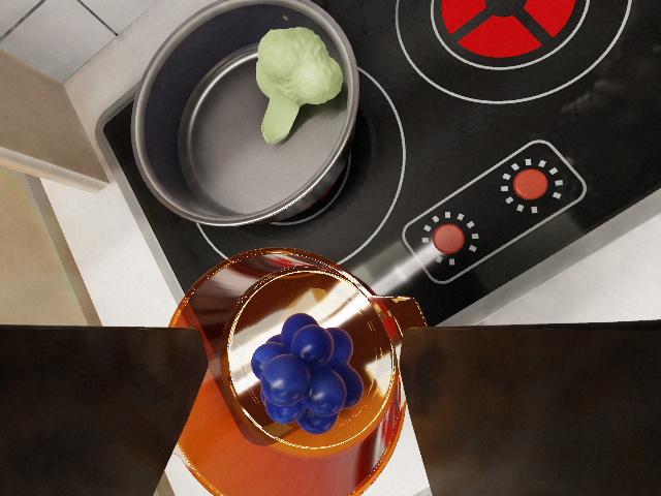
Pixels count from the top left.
Query: width of the blue toy grapes (centimeters)? A rough figure will do. Digits only.
Result: 4
Query: If you stretched a string from the blue toy grapes at (316, 360) straight to the green toy vegetable at (286, 71), how long would it be (centimeters)? A rough figure will do. Digits only.
Result: 11
Query: Where along the depth axis is the blue toy grapes, counting from the camera (centimeters)? A rough figure will do. Digits only.
Result: 12
